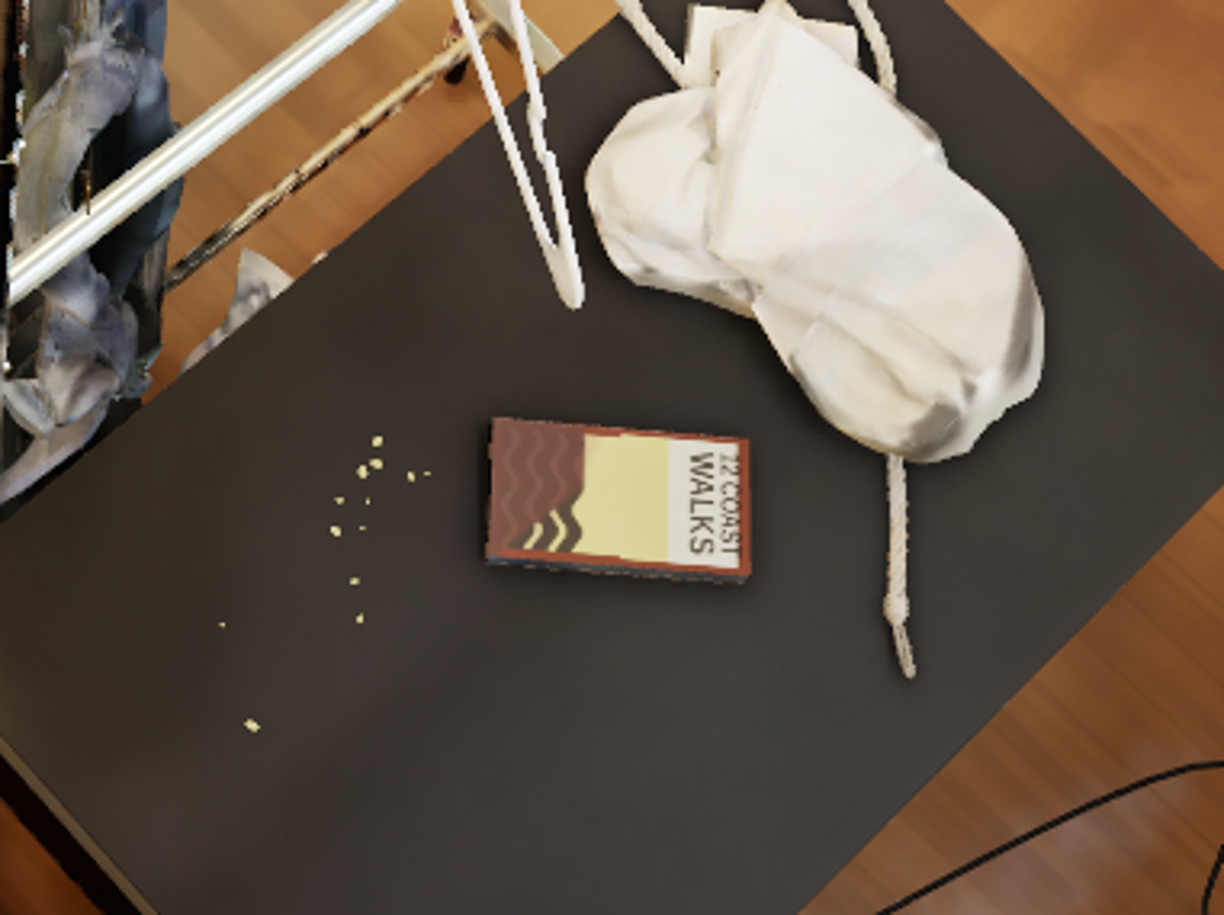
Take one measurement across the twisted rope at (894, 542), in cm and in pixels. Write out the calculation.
Actual span ≈ 15.2 cm
Opposite edges: (890, 453), (900, 664)
Span in the image = √((900 - 890)² + (664 - 453)²) = 211 px
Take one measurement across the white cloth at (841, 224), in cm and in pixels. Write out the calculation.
Actual span ≈ 33.5 cm
Opposite edges: (662, 96), (1040, 367)
Span in the image = √((1040 - 662)² + (367 - 96)²) = 465 px
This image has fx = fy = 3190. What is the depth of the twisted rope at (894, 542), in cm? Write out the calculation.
Distance from the camera = focal length × actual span / span in the image = 3190 × 15.2 / 211 = 229.8 cm
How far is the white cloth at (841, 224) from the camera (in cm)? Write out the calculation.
Distance from the camera = focal length × actual span / span in the image = 3190 × 33.5 / 465 = 229.8 cm
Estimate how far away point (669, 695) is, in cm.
219.7
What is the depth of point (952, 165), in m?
2.391
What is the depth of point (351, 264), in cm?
229.4
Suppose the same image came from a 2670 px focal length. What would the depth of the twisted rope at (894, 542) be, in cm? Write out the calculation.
Distance from the camera = focal length × actual span / span in the image = 2670 × 15.2 / 211 = 192.3 cm
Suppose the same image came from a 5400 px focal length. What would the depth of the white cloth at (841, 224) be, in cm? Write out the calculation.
Distance from the camera = focal length × actual span / span in the image = 5400 × 33.5 / 465 = 389.0 cm
